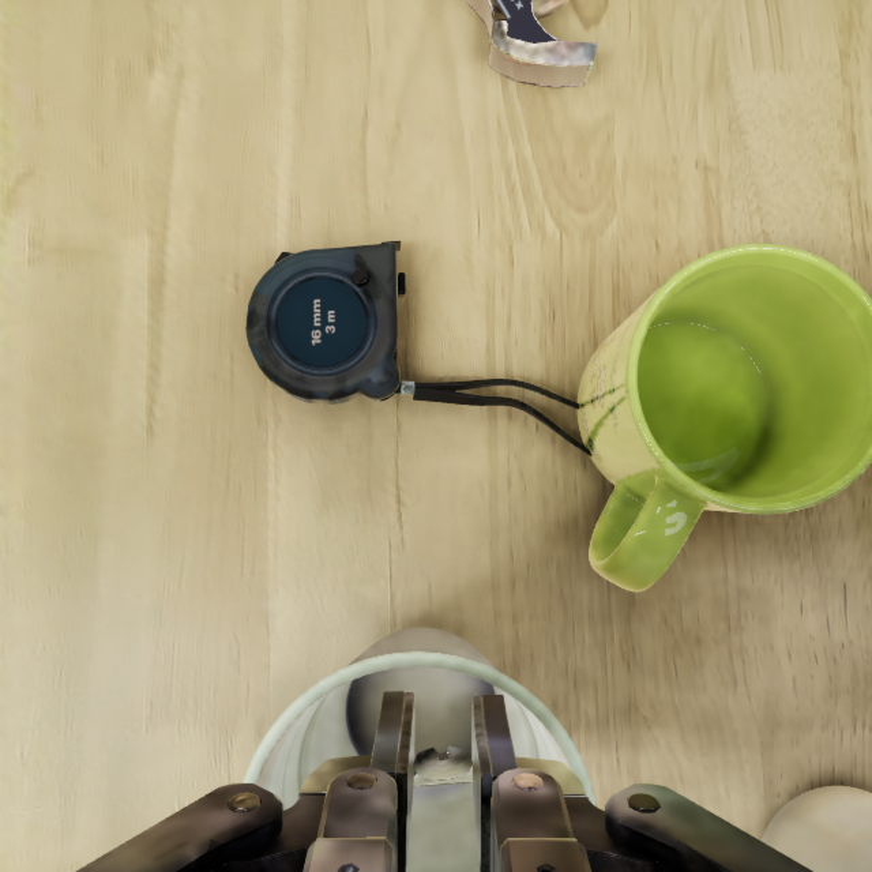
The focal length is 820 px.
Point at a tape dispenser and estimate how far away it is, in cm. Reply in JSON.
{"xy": [541, 61], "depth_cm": 34.1}
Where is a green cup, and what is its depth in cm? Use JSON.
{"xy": [680, 382], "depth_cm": 33.8}
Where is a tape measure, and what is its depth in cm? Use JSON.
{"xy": [350, 353], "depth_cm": 31.7}
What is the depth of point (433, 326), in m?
0.351
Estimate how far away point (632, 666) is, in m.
0.341
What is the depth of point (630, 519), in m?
0.326
